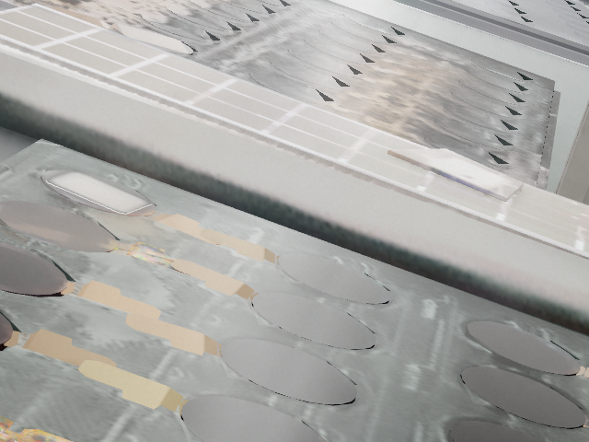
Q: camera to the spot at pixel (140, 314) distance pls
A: 498 millimeters
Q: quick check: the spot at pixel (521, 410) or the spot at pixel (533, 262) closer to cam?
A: The spot at pixel (521, 410)
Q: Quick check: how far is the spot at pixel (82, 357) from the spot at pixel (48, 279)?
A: 57 millimeters
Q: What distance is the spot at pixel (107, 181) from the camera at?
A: 621 millimeters
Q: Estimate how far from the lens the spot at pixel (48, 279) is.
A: 503 millimeters
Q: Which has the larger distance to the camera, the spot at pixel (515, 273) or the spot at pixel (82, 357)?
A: The spot at pixel (515, 273)
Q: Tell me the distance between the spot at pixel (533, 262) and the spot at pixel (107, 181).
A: 167 millimeters
